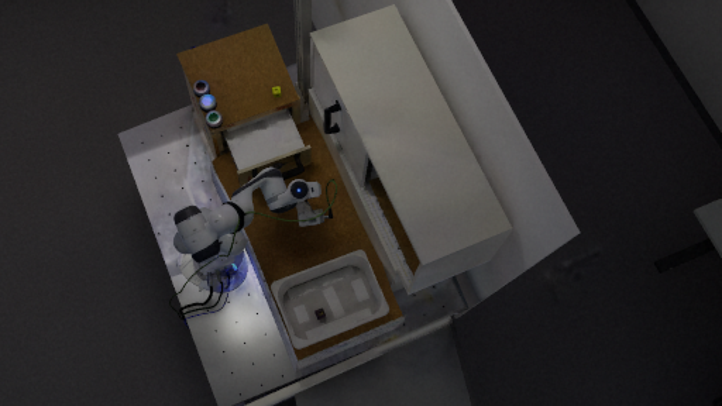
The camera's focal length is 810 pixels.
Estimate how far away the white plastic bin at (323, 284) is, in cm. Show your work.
Actual size ~ 41.3 cm
Edges: (283, 317), (376, 279)
Size in pixels = sqrt((376 - 283)**2 + (317 - 279)**2) = 100 px
Depth = focal length * actual size / size in pixels = 810 * 41.3 / 100 = 334.5 cm
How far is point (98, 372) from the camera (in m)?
4.209
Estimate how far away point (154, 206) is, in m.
3.706
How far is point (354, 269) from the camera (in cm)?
343.5
